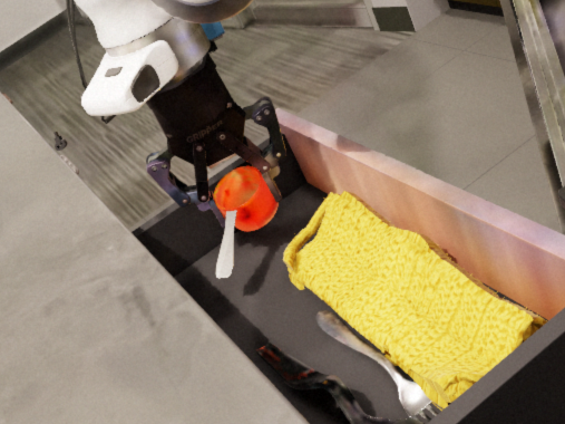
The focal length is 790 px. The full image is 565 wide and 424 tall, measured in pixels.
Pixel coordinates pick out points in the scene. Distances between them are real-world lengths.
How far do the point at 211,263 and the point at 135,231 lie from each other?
0.295 ft

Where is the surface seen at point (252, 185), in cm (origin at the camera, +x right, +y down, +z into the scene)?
(-3.2, -2.8, 84.4)

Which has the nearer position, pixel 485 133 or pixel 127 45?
pixel 127 45

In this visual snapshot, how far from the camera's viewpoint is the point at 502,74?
8.319 feet

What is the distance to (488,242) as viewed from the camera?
0.624 meters

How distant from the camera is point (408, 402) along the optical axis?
1.986 feet

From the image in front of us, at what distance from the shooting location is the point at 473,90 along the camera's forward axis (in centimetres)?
252.7

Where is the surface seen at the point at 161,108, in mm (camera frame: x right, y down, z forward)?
(-112, -95, 732)

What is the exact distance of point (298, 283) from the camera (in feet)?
2.537

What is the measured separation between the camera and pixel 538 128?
29.09 inches

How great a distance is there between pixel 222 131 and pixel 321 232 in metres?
0.139

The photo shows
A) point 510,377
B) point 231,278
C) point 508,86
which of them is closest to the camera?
point 510,377

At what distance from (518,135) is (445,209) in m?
1.677

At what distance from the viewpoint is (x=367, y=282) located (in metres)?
0.700

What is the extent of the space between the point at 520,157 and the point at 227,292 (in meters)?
1.519

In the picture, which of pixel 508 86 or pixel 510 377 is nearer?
pixel 510 377

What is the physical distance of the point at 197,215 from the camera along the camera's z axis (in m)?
0.872
